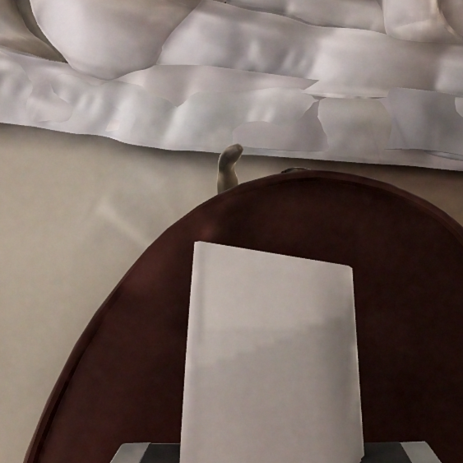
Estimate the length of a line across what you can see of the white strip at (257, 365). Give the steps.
Actual span ≈ 3.1 cm
Edges: (186, 362), (358, 371)
Span in the image = √((358 − 186)² + (371 − 362)²) = 172 px
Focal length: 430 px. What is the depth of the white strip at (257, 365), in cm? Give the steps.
Depth = focal length × actual span / span in the image = 430 × 3.1 / 172 = 7.8 cm
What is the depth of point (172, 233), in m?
0.165
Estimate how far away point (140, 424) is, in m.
0.144
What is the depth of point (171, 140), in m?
0.250
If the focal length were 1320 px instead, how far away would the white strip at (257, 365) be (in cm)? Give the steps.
Depth = focal length × actual span / span in the image = 1320 × 3.1 / 172 = 23.8 cm
